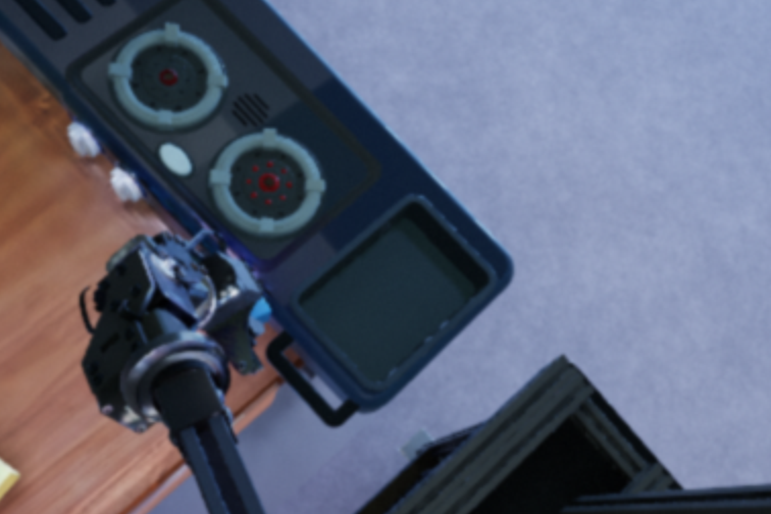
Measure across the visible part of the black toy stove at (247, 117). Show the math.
Physical size ≈ 18.3 cm
Endpoints: (153, 207), (317, 51)
Size in pixels = √((317 - 153)² + (207 - 51)²) = 226 px
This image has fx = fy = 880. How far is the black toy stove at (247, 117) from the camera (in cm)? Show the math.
Depth = focal length · physical size / size in pixels = 880 · 18.3 / 226 = 71.3 cm
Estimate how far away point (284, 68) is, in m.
0.703
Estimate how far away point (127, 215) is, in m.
0.690
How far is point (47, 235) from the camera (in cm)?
67.3
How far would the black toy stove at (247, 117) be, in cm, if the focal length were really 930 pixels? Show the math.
Depth = focal length · physical size / size in pixels = 930 · 18.3 / 226 = 75.3 cm
